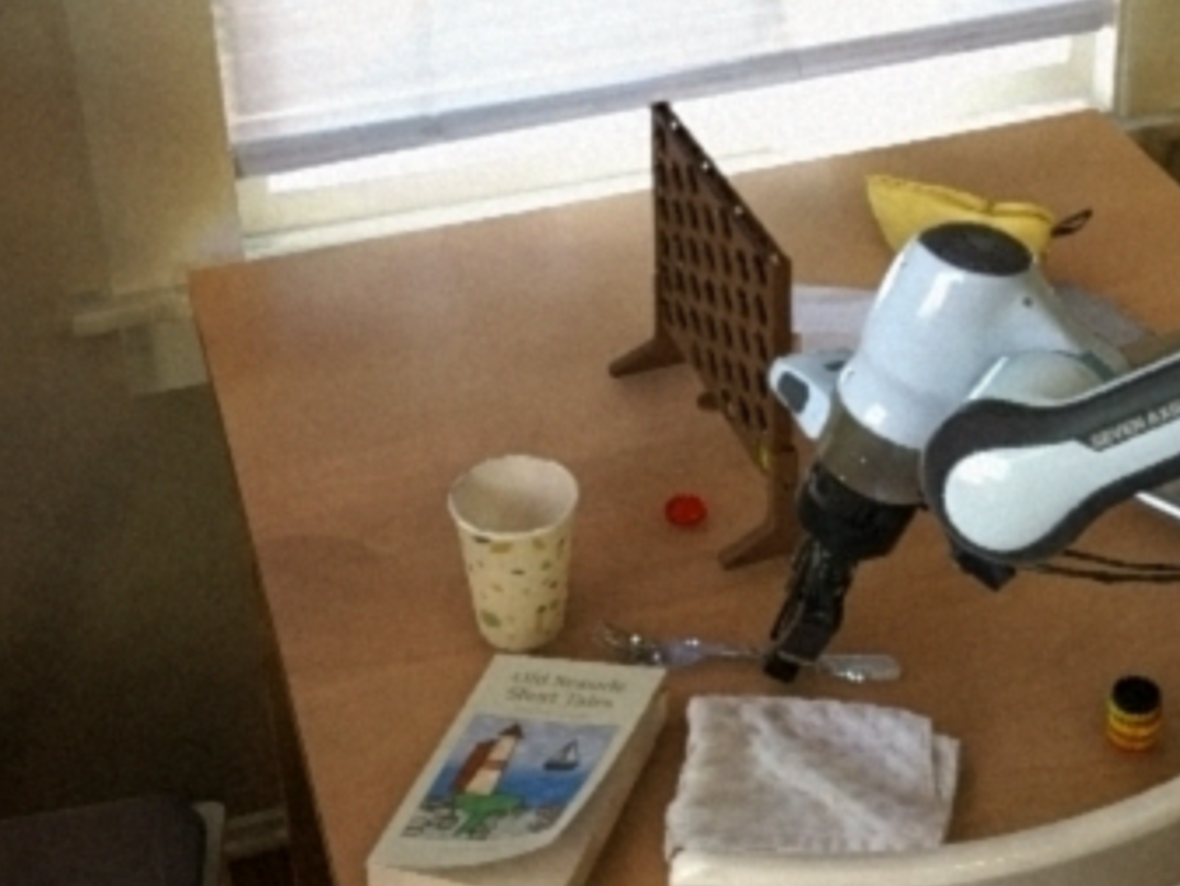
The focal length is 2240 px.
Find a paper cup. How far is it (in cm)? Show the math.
Position in the image: (505, 495)
Opposite edges: (494, 644), (520, 455)
Span in pixels = √((520 - 494)² + (644 - 455)²) = 191 px
Real span ≈ 13.0 cm
Depth = focal length × real span / span in pixels = 2240 × 13.0 / 191 = 152.5 cm
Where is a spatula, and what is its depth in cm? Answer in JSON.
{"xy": [1178, 516], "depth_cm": 163.7}
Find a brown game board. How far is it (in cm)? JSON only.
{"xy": [730, 299], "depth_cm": 166.0}
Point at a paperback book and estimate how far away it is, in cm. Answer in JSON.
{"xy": [526, 751], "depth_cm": 141.7}
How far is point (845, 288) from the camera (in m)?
1.945
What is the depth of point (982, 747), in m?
1.461
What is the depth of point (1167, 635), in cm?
155.4
